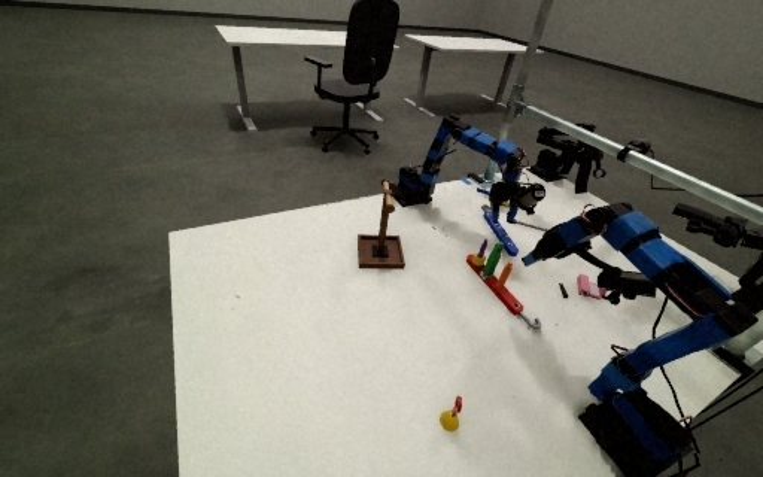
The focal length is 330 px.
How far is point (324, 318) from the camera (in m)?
0.596
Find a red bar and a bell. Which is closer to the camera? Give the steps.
Red bar: pixel (491, 282), depth ~ 69.3 cm
Bell: pixel (447, 424), depth ~ 46.5 cm
Comparison: 46.5 < 69.3
Answer: bell
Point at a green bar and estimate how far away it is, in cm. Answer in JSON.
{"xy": [496, 252], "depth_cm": 66.7}
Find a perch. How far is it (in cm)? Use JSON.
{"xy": [379, 245], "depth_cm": 72.4}
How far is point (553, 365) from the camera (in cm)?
56.8
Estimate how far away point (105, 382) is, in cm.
117.6
